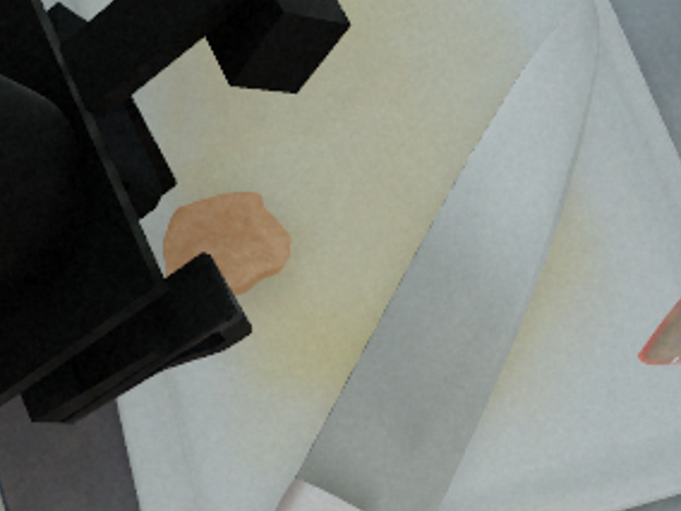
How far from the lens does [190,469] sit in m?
0.333

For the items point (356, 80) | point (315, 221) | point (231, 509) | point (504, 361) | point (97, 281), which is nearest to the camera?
point (97, 281)

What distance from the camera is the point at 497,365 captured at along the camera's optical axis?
352mm

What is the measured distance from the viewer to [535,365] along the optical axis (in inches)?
14.09

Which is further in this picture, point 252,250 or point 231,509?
point 252,250

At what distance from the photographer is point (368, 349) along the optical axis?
35.1 centimetres

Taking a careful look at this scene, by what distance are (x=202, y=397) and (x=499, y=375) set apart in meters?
0.113

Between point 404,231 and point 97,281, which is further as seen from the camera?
point 404,231

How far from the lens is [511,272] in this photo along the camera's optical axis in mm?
370

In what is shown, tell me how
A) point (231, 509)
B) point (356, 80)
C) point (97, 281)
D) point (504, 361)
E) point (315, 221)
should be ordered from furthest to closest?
point (356, 80) > point (315, 221) > point (504, 361) > point (231, 509) > point (97, 281)

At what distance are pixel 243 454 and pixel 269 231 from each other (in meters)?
0.085

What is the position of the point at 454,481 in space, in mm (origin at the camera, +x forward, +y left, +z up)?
(336, -42, -83)

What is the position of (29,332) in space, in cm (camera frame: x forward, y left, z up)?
(24.5, 8.2, -2.0)

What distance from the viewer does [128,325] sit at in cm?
26.0

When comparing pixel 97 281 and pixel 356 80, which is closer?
pixel 97 281

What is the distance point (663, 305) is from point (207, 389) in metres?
0.182

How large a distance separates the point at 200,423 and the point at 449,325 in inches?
4.01

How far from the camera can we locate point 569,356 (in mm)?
360

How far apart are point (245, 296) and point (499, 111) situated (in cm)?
13.4

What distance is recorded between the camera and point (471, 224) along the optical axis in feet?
1.240

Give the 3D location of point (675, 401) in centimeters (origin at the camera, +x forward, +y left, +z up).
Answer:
(35.5, -12.8, -5.6)

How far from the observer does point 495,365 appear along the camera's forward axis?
35.2 cm

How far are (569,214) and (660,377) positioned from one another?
0.076m
